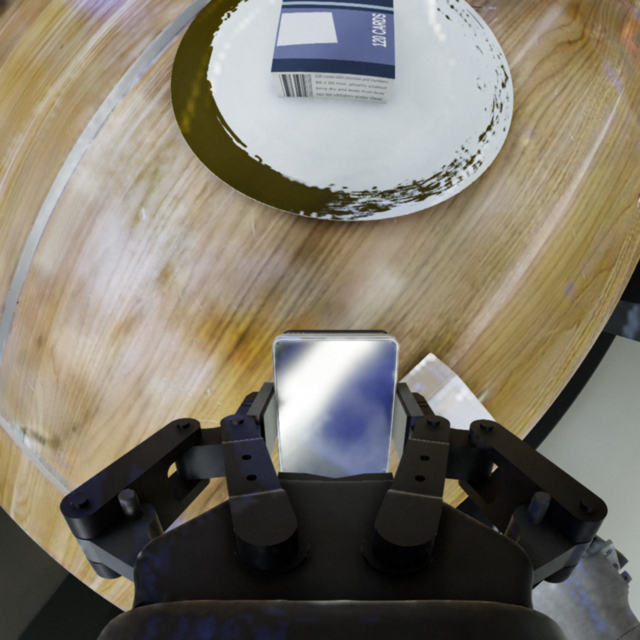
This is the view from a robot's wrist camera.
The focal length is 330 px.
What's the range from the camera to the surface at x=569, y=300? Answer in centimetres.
It's roughly 22 cm from the lens.
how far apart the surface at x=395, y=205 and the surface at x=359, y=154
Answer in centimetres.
About 5 cm, straight-line.
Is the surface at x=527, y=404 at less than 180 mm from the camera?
No
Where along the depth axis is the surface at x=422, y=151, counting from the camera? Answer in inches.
About 8 in from the camera.
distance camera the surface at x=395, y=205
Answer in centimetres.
That's 20 cm.
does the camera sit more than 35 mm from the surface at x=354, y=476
Yes
